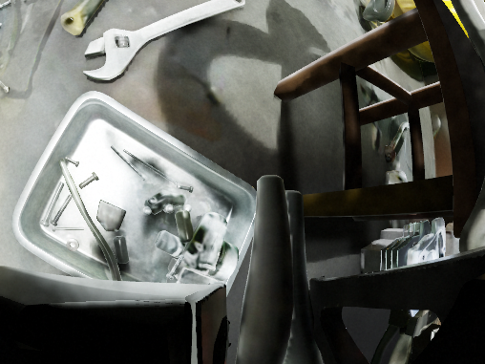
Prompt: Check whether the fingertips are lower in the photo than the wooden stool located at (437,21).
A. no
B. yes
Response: B

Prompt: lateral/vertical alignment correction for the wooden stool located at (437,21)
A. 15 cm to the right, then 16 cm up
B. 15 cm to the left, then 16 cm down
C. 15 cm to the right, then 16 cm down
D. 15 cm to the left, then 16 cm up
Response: A

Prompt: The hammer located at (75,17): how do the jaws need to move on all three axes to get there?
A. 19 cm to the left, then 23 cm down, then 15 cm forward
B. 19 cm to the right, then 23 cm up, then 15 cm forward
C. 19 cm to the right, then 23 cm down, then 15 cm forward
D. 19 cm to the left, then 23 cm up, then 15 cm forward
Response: D

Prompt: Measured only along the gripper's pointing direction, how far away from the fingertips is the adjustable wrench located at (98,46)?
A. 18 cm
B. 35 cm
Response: A

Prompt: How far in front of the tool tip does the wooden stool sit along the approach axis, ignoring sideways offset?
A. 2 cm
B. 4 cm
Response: B

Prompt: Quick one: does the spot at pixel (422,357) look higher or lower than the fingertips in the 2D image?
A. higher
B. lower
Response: B

